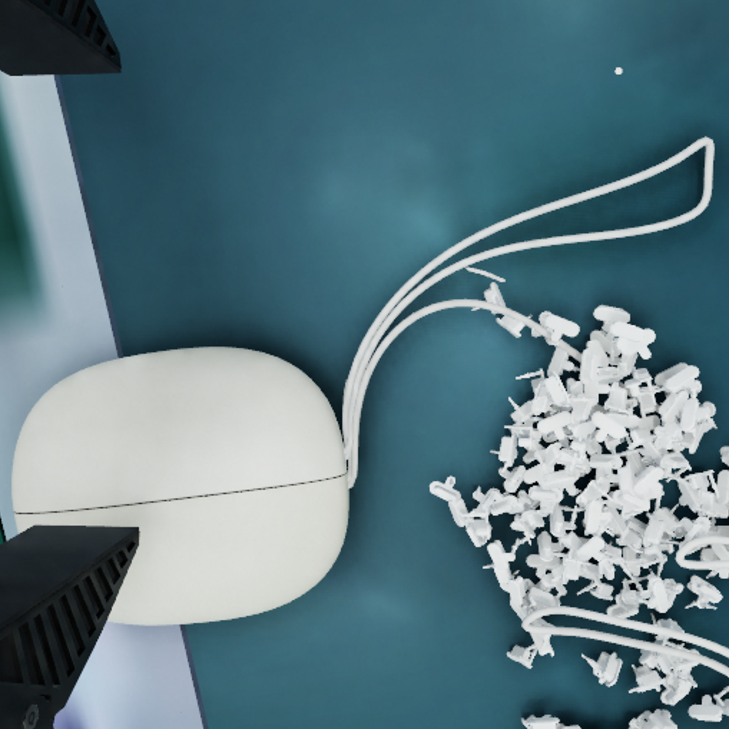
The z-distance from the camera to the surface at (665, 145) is two hundred twenty-two millimetres.
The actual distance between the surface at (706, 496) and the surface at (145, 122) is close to two hundred sixteen millimetres.
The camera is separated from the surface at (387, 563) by two hundred forty-three millimetres.
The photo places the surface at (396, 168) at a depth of two hundred thirty-two millimetres.
